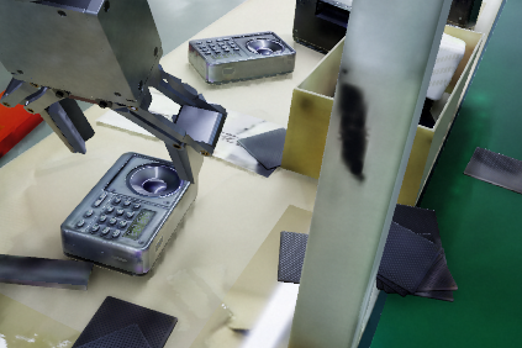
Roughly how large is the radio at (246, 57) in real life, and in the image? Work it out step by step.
Real span ≈ 12.0 cm
Edges: (191, 64), (295, 51)
Span in the image = sqrt((295 - 191)^2 + (64 - 51)^2) = 105 px
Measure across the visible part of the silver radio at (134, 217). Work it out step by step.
Real span ≈ 7.3 cm
Edges: (90, 190), (170, 240)
Span in the image = sqrt((170 - 90)^2 + (240 - 190)^2) = 94 px
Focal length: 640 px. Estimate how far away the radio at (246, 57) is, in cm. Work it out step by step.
Depth = focal length * real span / span in the image = 640 * 12.0 / 105 = 73.1 cm
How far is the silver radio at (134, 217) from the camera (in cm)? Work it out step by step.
Depth = focal length * real span / span in the image = 640 * 7.3 / 94 = 49.7 cm
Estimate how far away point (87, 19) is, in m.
0.290
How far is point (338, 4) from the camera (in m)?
0.755
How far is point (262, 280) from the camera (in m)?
0.467
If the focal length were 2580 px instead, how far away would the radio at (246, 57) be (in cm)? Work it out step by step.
Depth = focal length * real span / span in the image = 2580 * 12.0 / 105 = 294.9 cm
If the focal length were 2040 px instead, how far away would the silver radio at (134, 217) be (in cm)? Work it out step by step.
Depth = focal length * real span / span in the image = 2040 * 7.3 / 94 = 158.4 cm
